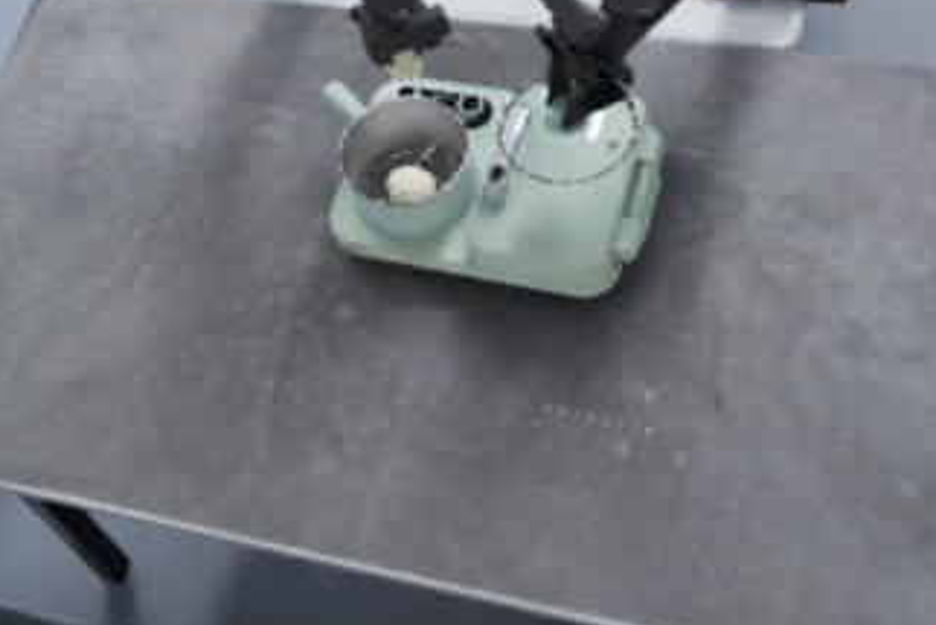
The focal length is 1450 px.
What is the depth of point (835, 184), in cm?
172.8
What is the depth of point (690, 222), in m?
1.745
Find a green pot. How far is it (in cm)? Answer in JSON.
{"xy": [364, 140], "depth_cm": 179.7}
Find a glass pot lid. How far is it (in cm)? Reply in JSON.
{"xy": [521, 143], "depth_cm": 162.2}
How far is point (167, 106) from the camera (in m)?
2.037
